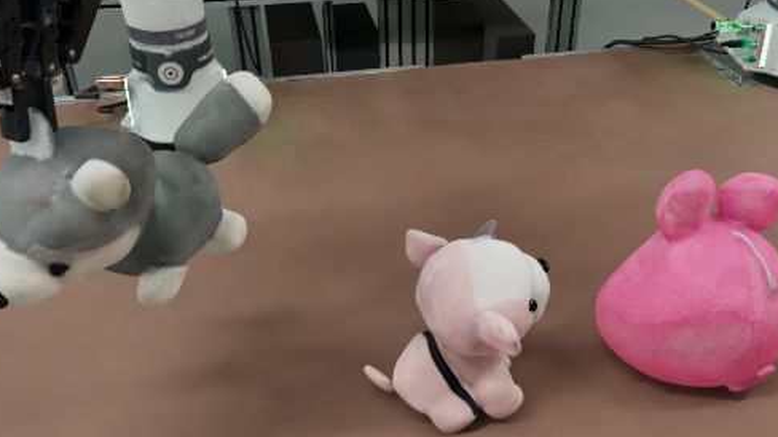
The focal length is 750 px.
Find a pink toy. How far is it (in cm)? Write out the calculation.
Pixel: (676, 281)
Endpoints: (688, 385), (714, 180)
Apparent size = √((714 - 688)² + (385 - 180)²) = 207 px
Physical size ≈ 19.5 cm
Distance from the camera = focal length · physical size / apparent size = 750 · 19.5 / 207 = 70.7 cm
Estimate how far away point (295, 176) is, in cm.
108.4
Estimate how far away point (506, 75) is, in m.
1.37
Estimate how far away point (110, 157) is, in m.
0.51
